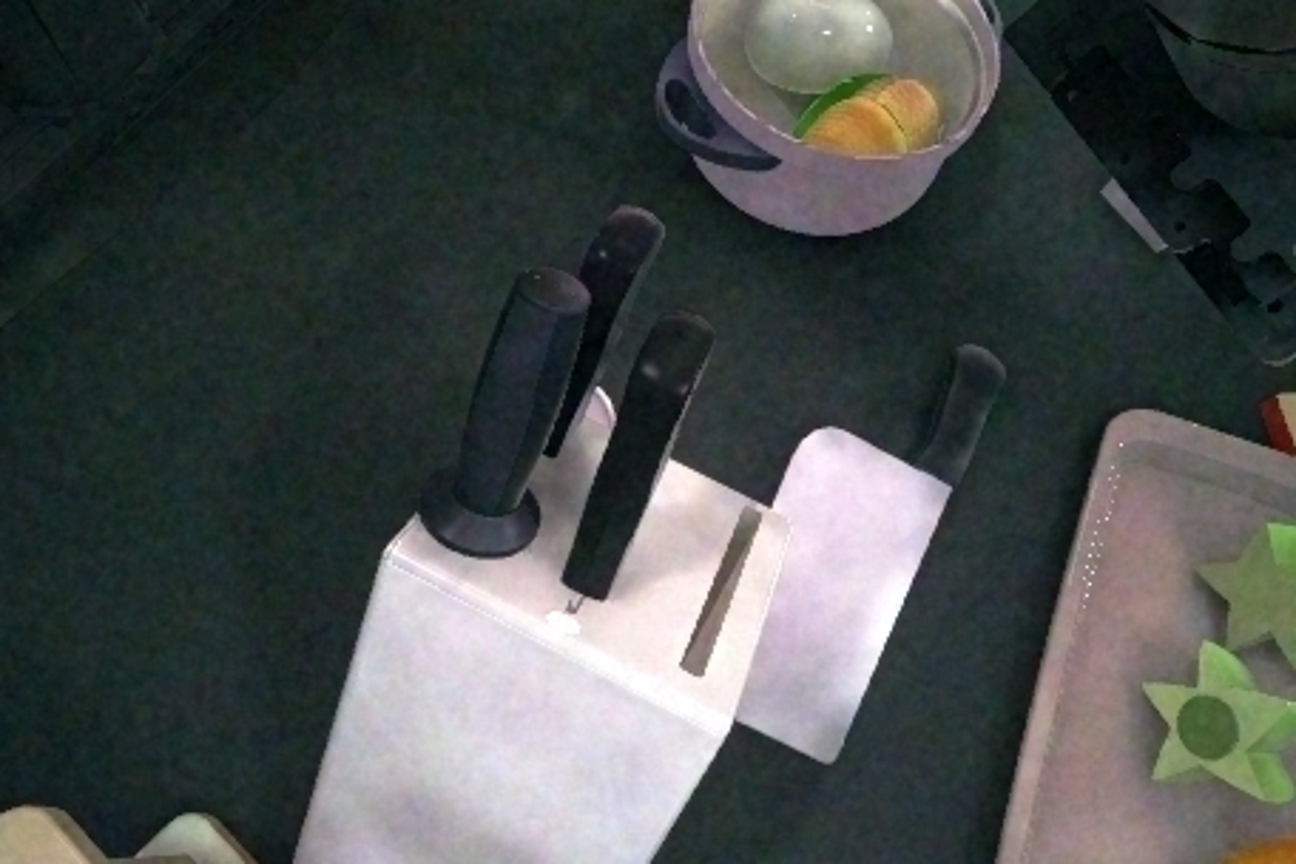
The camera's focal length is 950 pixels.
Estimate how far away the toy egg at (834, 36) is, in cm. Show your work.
True size ≈ 5.9 cm
Edges: (745, 36), (892, 36)
Size in the image = 892 - 745 = 147 px
Depth = focal length * true size / size in the image = 950 * 5.9 / 147 = 38.1 cm
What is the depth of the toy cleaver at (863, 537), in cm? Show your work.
True size ≈ 5.4 cm
Edges: (773, 497), (920, 563)
Size in the image = sqrt((920 - 773)^2 + (563 - 497)^2) = 161 px
Depth = focal length * true size / size in the image = 950 * 5.4 / 161 = 31.9 cm
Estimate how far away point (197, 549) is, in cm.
29.7
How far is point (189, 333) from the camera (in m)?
0.33
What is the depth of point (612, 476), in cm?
16.1
